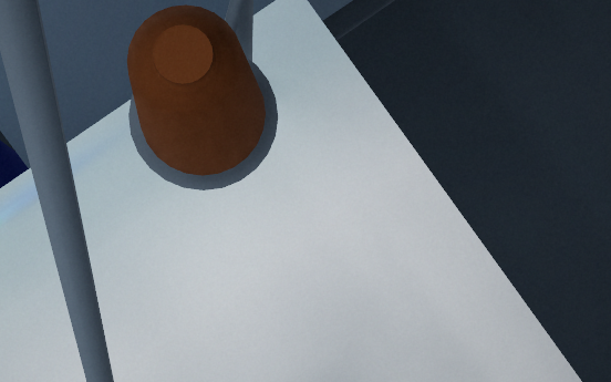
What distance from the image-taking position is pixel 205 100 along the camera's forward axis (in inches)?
10.48

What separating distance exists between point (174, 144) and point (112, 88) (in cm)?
48.9

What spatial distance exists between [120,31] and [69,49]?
5.9 centimetres

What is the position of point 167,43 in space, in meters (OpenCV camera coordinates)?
(-0.050, -0.054, 0.258)

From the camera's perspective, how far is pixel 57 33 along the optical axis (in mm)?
777

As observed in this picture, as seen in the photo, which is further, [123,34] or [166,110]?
[123,34]

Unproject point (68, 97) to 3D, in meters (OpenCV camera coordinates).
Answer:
(-0.258, -0.101, 0.760)

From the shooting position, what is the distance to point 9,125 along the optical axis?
747 mm

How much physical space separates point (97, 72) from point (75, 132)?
7.1 cm

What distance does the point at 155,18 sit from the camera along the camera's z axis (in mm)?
268

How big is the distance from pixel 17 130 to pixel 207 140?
0.52 metres

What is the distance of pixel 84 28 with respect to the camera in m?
0.78

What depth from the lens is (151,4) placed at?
30.94 inches

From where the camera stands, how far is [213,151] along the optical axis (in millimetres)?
321

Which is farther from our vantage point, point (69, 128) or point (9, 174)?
point (9, 174)

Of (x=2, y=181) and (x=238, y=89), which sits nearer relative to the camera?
(x=238, y=89)

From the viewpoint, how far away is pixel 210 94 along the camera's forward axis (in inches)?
10.49
